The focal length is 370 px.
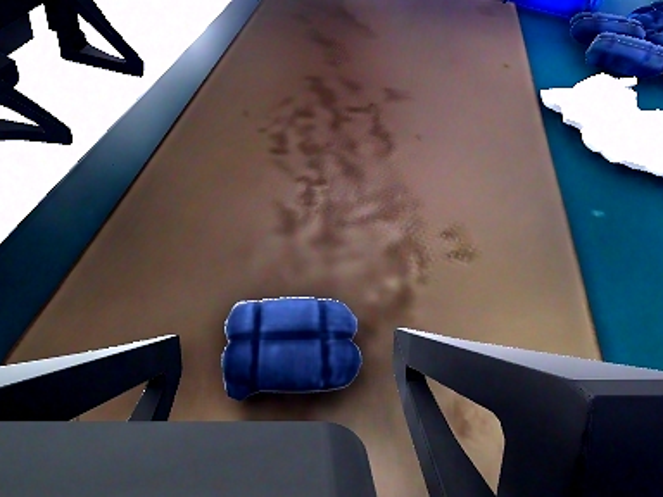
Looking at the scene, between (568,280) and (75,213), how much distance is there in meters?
0.239

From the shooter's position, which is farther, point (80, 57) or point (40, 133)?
point (80, 57)

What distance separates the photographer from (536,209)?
19.7 cm

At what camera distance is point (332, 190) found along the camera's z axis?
7.70 inches

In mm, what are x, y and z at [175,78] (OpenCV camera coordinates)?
(-113, -122, 254)

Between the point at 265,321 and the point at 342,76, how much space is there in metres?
0.199

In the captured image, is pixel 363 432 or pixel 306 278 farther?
pixel 306 278

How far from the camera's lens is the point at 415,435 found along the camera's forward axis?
0.339ft

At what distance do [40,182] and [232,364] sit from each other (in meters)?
1.511

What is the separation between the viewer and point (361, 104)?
0.243 m

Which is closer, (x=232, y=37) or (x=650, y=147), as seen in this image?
(x=650, y=147)

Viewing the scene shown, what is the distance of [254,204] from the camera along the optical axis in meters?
0.186

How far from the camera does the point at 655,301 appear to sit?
0.577 ft

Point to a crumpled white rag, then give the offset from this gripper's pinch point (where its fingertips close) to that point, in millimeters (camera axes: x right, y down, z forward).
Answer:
(610, 114), offset (179, -114, 111)

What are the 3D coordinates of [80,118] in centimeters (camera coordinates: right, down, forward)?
(-104.8, -54.3, 143.5)

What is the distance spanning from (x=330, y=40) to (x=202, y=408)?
0.278 m

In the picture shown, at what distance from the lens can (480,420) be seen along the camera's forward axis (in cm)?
13.5

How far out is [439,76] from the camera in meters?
0.269
